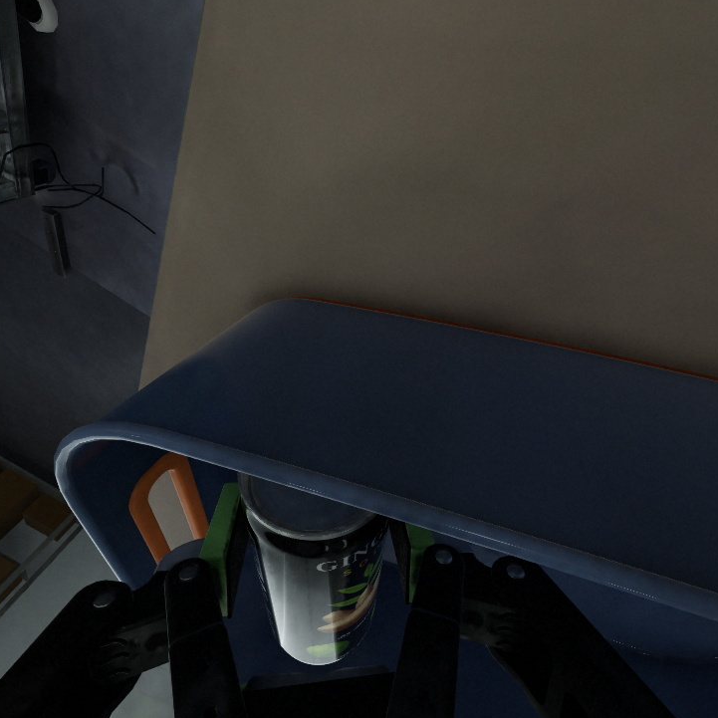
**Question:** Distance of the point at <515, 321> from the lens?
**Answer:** 5.4 inches

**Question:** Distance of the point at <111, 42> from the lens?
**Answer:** 39.1 inches

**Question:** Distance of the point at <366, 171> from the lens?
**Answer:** 4.9 inches

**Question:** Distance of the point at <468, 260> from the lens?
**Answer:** 5.1 inches

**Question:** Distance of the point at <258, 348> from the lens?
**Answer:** 4.7 inches

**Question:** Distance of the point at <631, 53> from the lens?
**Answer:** 3.6 inches

